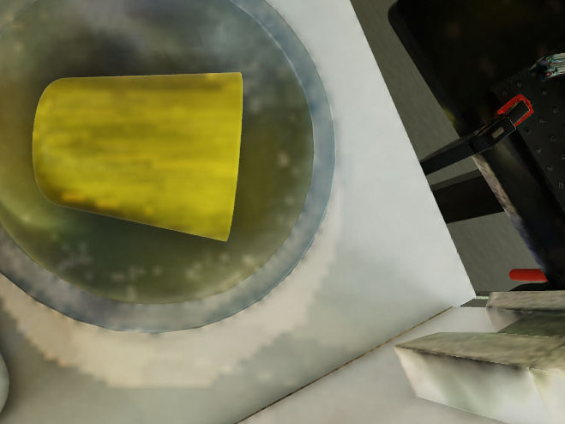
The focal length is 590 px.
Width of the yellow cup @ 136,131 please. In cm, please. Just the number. 8.3
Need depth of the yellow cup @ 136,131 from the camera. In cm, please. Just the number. 23.5
